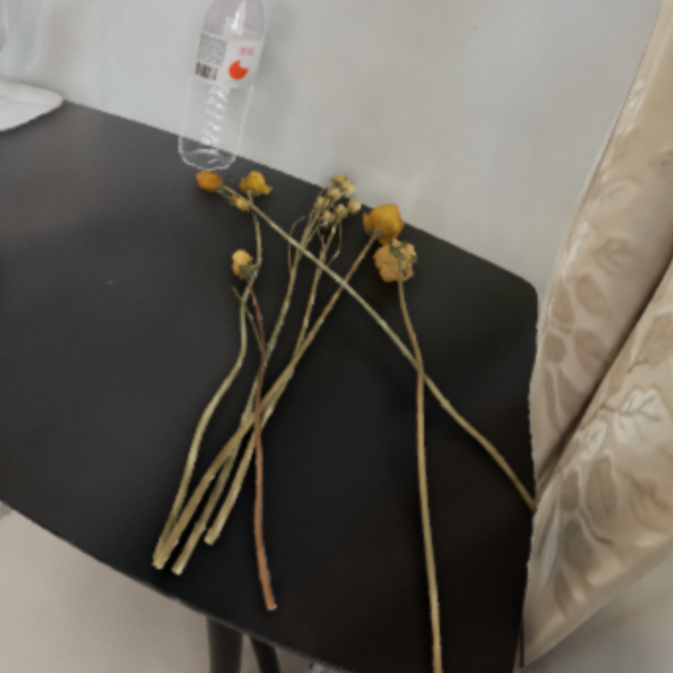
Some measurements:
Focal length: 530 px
the pale yellow dried rose stem at (395, 267) distance to camera = 18.3 in.
the clear water bottle at (226, 14) vs the surface at (38, 108) farther = The surface at (38, 108).
lens-to-surface at (59, 169) distance = 18.2 in.
distance from camera to the surface at (214, 379) = 13.4 in.
